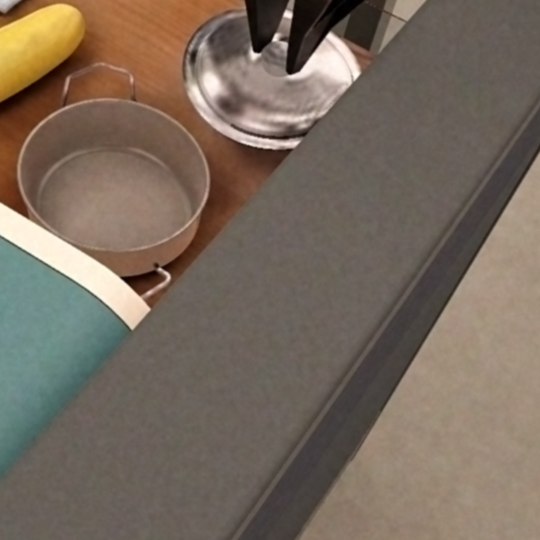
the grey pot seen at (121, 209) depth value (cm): 49.2
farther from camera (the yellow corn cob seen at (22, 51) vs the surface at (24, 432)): yellow corn cob seen at (22, 51)
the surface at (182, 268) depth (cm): 48.1
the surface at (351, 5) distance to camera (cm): 46.6
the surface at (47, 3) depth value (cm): 56.1
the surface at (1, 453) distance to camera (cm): 26.6
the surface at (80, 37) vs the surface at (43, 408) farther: surface at (80, 37)
